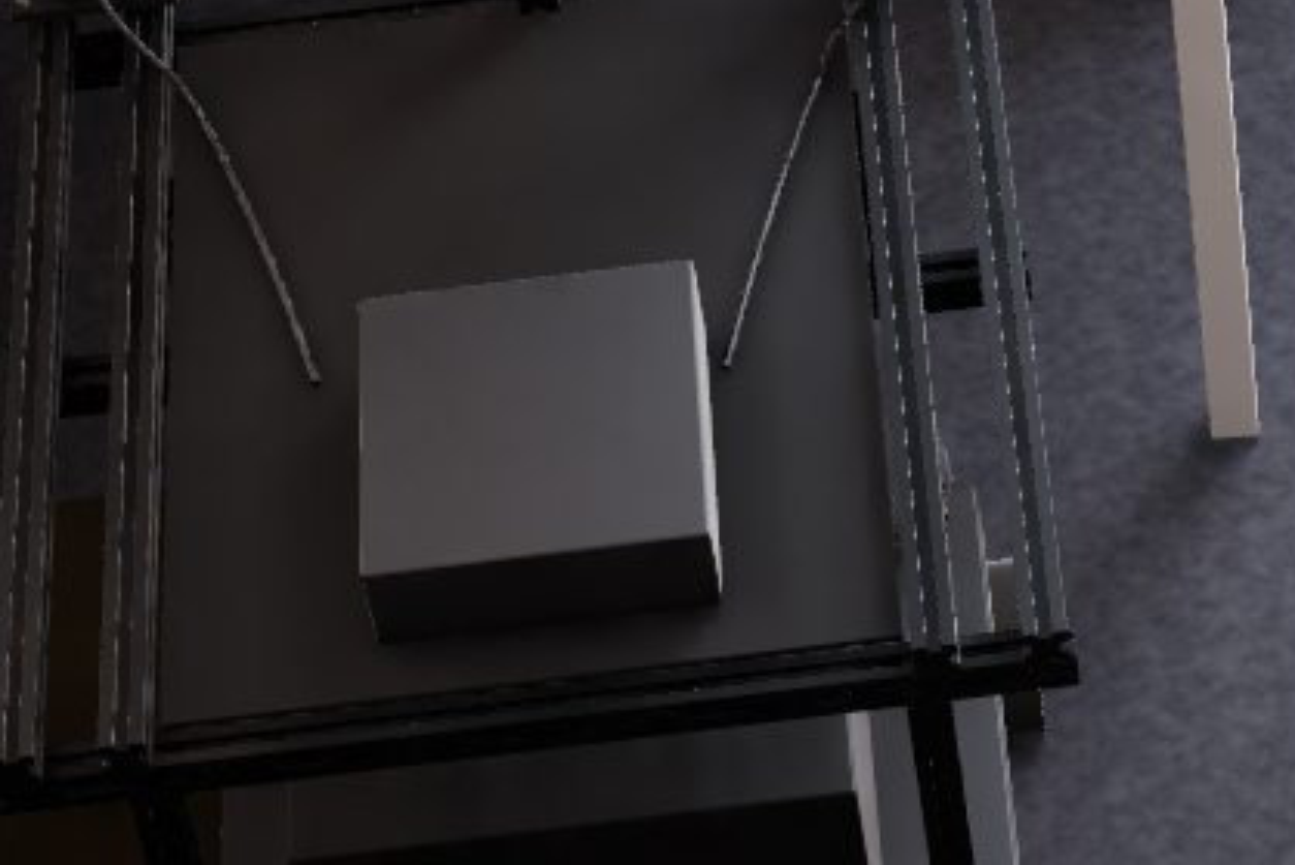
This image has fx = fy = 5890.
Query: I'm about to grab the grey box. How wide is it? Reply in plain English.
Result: About 24 cm, judging by the image.
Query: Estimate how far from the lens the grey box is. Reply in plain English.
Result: Somewhere near 391 cm.
